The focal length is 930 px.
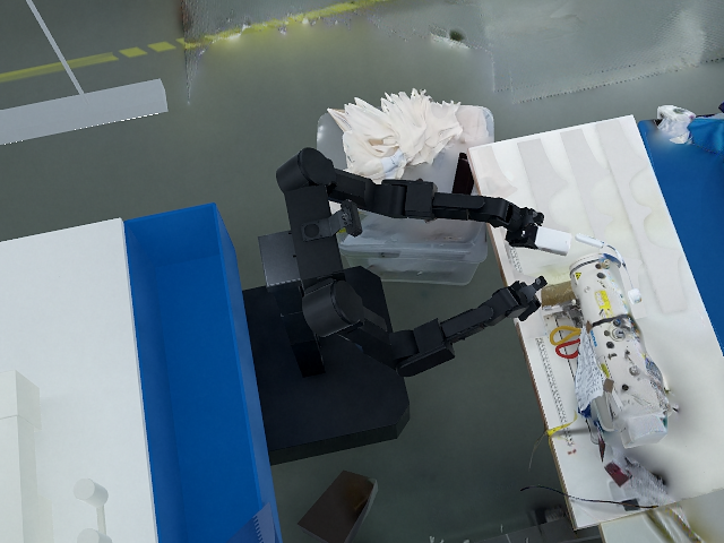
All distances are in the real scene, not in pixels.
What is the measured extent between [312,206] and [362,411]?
1003mm

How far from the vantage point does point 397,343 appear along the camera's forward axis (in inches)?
103.41

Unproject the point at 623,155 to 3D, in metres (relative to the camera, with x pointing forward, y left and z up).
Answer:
(2.956, -0.828, 0.367)

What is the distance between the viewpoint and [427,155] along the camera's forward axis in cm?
311.6

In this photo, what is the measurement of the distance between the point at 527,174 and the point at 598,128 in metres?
0.288

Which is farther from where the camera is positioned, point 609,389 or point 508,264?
point 508,264

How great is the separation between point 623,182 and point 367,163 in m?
0.809

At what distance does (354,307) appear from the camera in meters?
2.383

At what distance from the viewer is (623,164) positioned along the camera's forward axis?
2943 millimetres

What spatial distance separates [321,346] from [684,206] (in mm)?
1394

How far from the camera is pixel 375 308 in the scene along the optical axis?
10.988ft

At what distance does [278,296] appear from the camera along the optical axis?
2591 mm

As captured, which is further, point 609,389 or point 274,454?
point 274,454

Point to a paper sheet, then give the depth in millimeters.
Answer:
[585, 362], 2578 millimeters

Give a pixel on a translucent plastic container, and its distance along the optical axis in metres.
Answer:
(473, 251), 3.339 metres

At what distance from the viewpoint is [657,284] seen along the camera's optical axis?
2.775m

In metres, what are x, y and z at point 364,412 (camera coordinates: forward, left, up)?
(3.199, -0.010, -0.482)

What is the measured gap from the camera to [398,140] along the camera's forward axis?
9.888 ft

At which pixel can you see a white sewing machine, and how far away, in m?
(612, 315), 2.506 m

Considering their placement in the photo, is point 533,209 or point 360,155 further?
point 360,155
